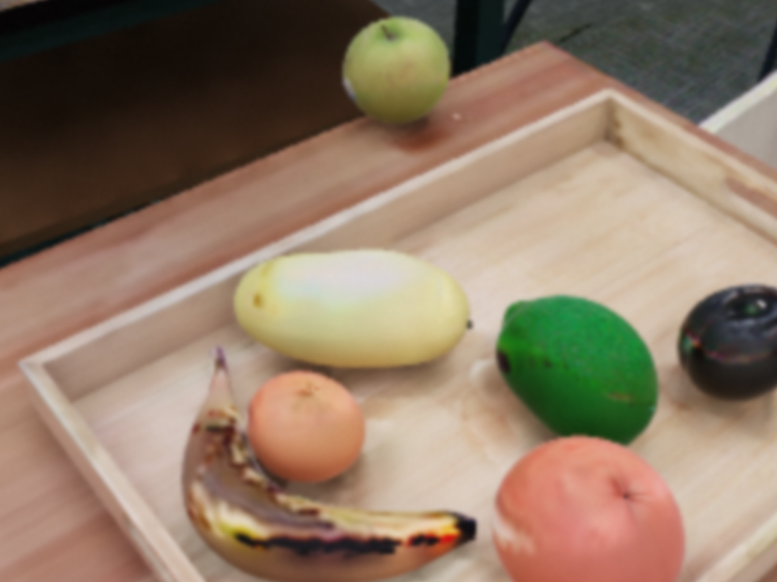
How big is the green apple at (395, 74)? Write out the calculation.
Real size: about 6.9 cm
Edge pixels: (395, 16), (395, 121)
Size in the image = 121 - 16 = 105 px
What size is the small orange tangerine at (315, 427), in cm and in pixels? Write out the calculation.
Real size: about 5.3 cm
Edge pixels: (245, 427), (364, 427)
Size in the image = 364 - 245 = 119 px
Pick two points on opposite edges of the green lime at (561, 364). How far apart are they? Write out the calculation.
Real size: about 7.7 cm
Edge pixels: (496, 354), (659, 381)
Size in the image = sqrt((659 - 496)^2 + (381 - 354)^2) = 165 px
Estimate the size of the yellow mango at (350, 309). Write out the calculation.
Real size: about 11.7 cm
Edge pixels: (234, 309), (469, 309)
Size in the image = 469 - 234 = 235 px
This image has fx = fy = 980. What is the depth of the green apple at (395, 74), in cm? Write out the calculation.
Distance = focal length * real size / size in the image = 980 * 6.9 / 105 = 64.4 cm
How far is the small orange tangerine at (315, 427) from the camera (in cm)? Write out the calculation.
Distance = focal length * real size / size in the image = 980 * 5.3 / 119 = 43.6 cm
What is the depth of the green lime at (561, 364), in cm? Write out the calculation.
Distance = focal length * real size / size in the image = 980 * 7.7 / 165 = 45.7 cm
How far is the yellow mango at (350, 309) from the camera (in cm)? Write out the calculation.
Distance = focal length * real size / size in the image = 980 * 11.7 / 235 = 48.8 cm
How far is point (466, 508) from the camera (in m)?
0.452
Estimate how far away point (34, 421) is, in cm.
48.5
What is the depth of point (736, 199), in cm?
60.5
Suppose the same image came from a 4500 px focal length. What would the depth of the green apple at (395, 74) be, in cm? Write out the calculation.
Distance = focal length * real size / size in the image = 4500 * 6.9 / 105 = 295.7 cm
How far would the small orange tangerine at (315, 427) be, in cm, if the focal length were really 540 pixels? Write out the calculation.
Distance = focal length * real size / size in the image = 540 * 5.3 / 119 = 24.1 cm
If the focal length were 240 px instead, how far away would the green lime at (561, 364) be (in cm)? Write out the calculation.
Distance = focal length * real size / size in the image = 240 * 7.7 / 165 = 11.2 cm
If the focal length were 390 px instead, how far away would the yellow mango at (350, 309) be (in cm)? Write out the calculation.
Distance = focal length * real size / size in the image = 390 * 11.7 / 235 = 19.4 cm
